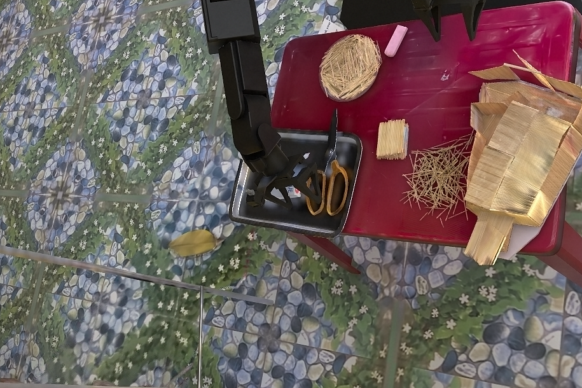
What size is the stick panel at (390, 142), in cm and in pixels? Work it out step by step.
Real size ≈ 7.0 cm
Edges: (389, 155), (393, 120)
Size in the image = sqrt((393 - 389)^2 + (155 - 120)^2) = 35 px
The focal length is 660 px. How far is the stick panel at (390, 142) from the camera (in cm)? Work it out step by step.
Distance = focal length * real size / size in the image = 660 * 7.0 / 35 = 132.0 cm
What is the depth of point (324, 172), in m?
1.360
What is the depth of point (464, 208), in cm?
117.5
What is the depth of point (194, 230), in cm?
226.0
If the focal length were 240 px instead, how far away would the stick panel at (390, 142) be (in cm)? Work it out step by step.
Distance = focal length * real size / size in the image = 240 * 7.0 / 35 = 48.0 cm
